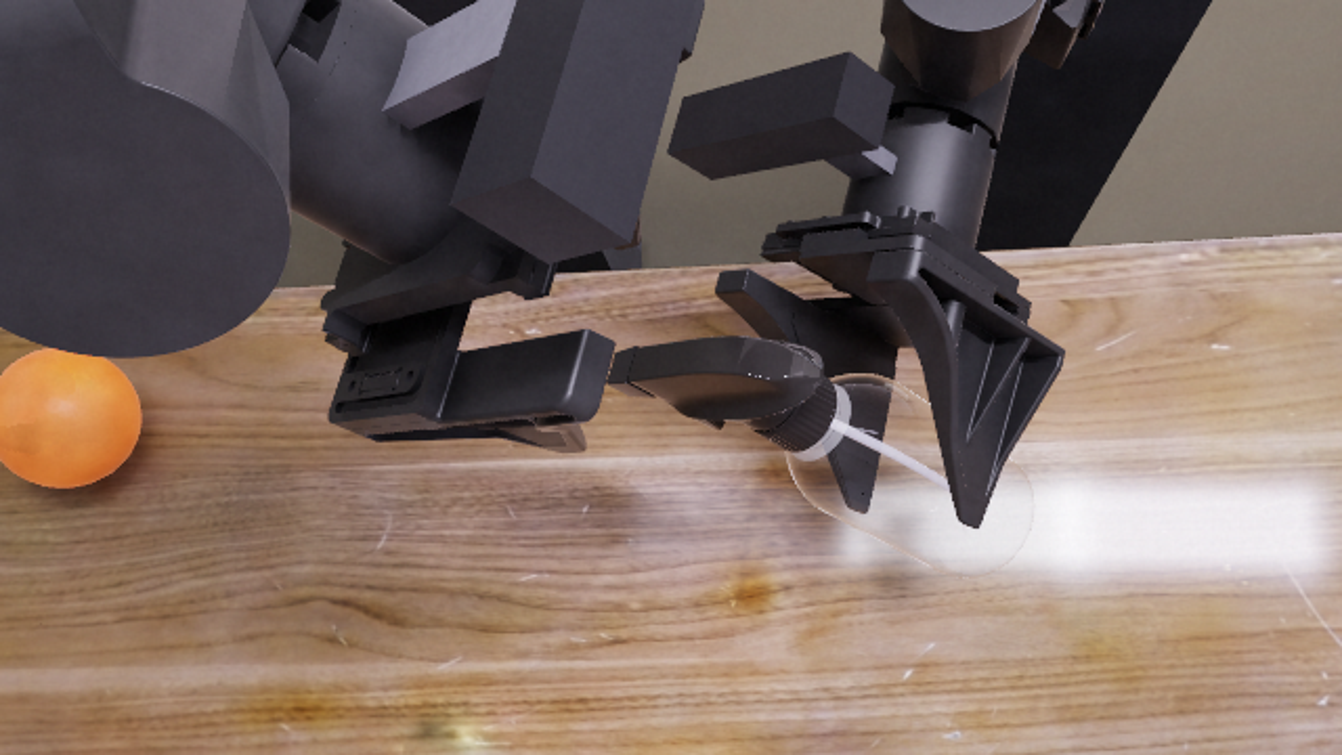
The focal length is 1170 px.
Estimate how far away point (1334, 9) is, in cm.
157.1
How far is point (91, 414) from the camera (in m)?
0.607
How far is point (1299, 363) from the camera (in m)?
0.603
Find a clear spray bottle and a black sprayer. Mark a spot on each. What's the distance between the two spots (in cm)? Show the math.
Clear spray bottle: at (881, 485), depth ≈ 44.7 cm
Black sprayer: at (707, 372), depth ≈ 41.6 cm
Offset across the image ≈ 8.0 cm
Depth offset = 44.7 − 41.6 = 3.1 cm
Distance = √(offset across the image² + depth offset²) = √(8.0² + 3.1²) = 8.6 cm
